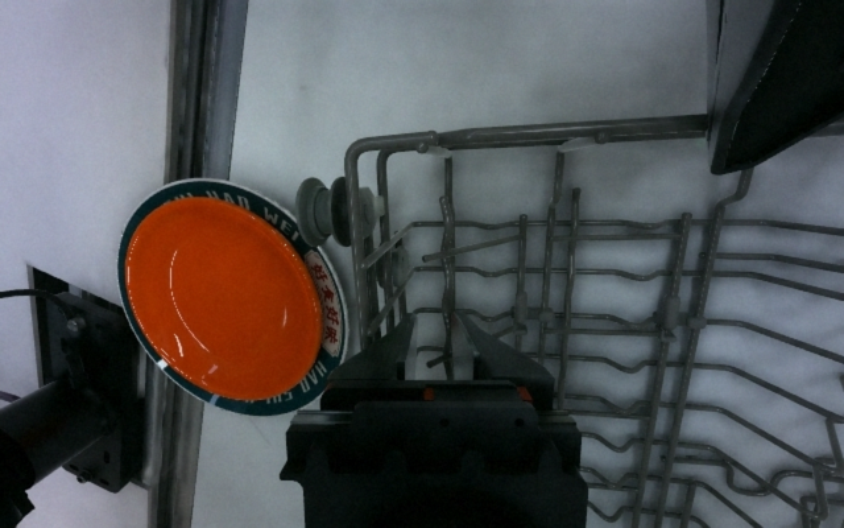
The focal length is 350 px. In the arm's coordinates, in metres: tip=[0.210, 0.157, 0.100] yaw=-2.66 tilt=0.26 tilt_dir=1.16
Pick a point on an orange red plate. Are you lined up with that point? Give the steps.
Orange red plate: pixel (223, 343)
Where the gripper would land: (446, 300)
Offset right in the picture ≈ -0.171 m
Offset up in the picture ≈ -0.047 m
Picture right, in the arm's axes = (cos(yaw), sin(yaw)) = (cos(-2.66), sin(-2.66)) = (-0.886, -0.463)
Picture up, in the arm's axes = (-sin(yaw), cos(yaw)) = (0.463, -0.886)
Move = offset right × picture right + offset up × picture up = -0.171 × (-0.886, -0.463) + (-0.047) × (0.463, -0.886) = (0.130, 0.121) m
New position = tip + move = (0.210, 0.157) + (0.130, 0.121) = (0.340, 0.278) m
Length of the move = √(0.130² + 0.121²) = 0.178 m
Lined up (within 0.02 m)? 0.178 ≥ 0.02, so no
